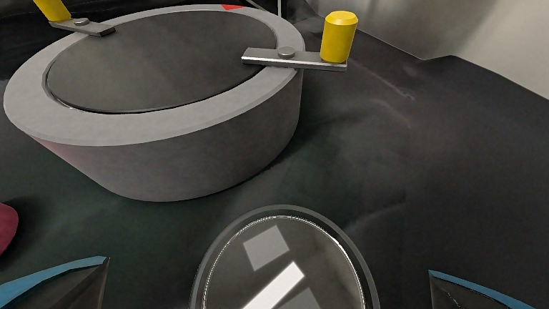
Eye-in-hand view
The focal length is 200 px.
Q1. What's the along-axis gap between the gripper tips and the spot at column 260, row 41?
A1. Roughly 2.1 inches

Q2. What's the along-axis gap between the gripper tips and the spot at column 41, row 4?
A2. Roughly 2.4 inches

Q3. What's the along-axis gap between the gripper tips and the spot at column 343, row 61?
A3. Roughly 0.8 inches

